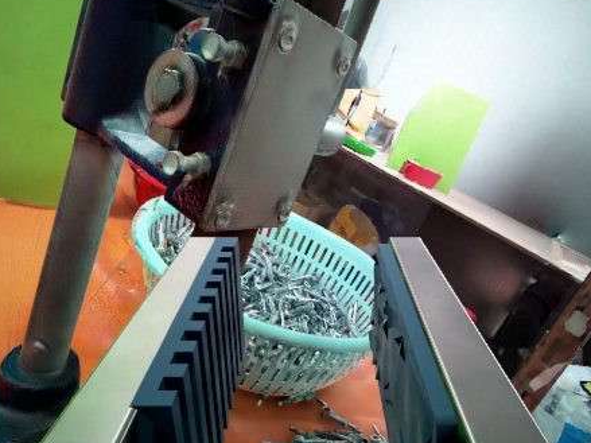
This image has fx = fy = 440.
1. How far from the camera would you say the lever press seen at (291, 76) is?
16.9 centimetres.
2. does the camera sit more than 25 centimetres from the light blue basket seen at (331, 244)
Yes.
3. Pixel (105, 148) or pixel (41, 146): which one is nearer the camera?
Pixel (105, 148).
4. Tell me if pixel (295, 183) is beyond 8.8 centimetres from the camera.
Yes.
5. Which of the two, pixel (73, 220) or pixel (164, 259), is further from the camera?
Pixel (164, 259).
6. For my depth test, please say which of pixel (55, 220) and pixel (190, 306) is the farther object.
Pixel (55, 220).
